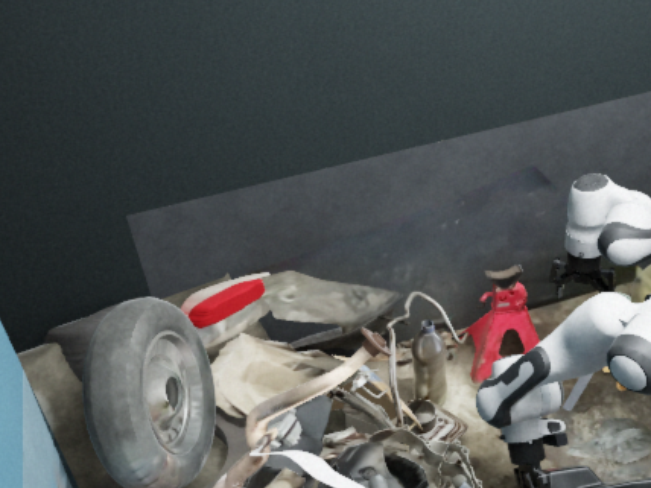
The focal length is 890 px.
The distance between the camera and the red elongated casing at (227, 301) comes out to 1.9 m.
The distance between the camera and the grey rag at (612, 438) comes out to 2.1 m.
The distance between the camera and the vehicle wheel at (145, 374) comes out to 1.7 m.
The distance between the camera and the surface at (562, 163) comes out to 2.2 m.
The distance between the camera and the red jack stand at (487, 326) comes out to 2.2 m.
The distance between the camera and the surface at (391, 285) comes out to 2.3 m.
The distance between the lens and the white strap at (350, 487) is 1.6 m.
